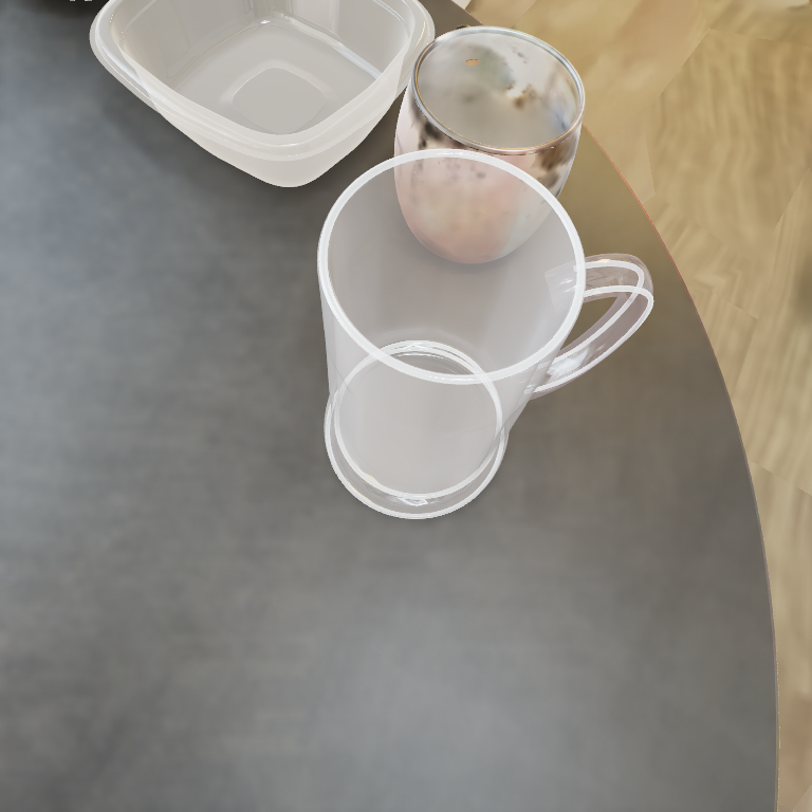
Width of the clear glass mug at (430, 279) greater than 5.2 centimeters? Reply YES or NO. YES
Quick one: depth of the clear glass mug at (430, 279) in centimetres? 29.9
